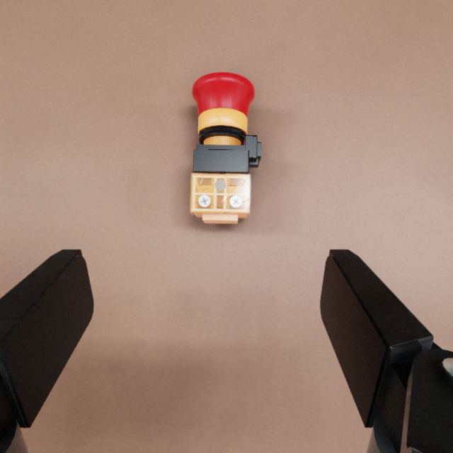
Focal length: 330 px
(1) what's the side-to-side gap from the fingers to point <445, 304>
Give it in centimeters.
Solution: 14.1 centimeters right
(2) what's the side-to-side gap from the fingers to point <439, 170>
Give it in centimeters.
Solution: 14.4 centimeters right
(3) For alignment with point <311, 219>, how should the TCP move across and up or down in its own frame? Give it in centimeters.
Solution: 6.0 centimeters right / 2.6 centimeters down
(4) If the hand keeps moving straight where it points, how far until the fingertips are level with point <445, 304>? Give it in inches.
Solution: around 2.9 inches
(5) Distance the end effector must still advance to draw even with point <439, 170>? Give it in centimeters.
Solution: around 11.8 centimeters
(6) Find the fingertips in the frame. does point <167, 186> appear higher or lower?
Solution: higher
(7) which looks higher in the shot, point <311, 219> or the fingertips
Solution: point <311, 219>
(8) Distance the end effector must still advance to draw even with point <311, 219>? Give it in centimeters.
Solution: around 10.3 centimeters
